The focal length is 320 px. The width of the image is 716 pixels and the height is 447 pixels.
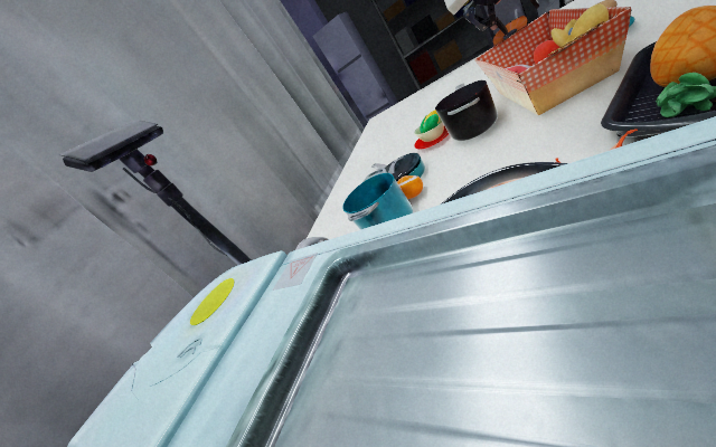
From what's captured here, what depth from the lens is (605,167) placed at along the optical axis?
143 mm

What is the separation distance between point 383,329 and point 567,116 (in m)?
0.576

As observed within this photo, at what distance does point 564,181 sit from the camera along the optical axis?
15.1 cm

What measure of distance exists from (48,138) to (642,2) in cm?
122.2

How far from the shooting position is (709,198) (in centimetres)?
11.7

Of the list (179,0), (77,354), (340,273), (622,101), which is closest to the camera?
(340,273)

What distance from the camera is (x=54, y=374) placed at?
509mm

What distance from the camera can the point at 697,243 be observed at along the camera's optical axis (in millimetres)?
107

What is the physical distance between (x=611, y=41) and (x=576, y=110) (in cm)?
11.3

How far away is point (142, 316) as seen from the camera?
59.3 centimetres

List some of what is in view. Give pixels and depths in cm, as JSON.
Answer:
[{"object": "pineapple plush toy", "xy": [675, 53], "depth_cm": 40.8}, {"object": "black pot", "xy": [467, 102], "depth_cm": 63.9}, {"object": "red checkered basket", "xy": [547, 76], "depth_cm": 55.1}]

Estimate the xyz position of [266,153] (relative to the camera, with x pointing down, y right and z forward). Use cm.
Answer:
(-20.9, -27.3, 94.6)

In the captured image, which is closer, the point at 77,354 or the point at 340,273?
the point at 340,273

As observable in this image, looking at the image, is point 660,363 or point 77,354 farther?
point 77,354

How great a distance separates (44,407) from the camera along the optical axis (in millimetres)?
497

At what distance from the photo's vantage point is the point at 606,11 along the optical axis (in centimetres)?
52.0

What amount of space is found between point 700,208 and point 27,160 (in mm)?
784

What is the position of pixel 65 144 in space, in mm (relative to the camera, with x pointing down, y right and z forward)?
(-139, -517, 559)
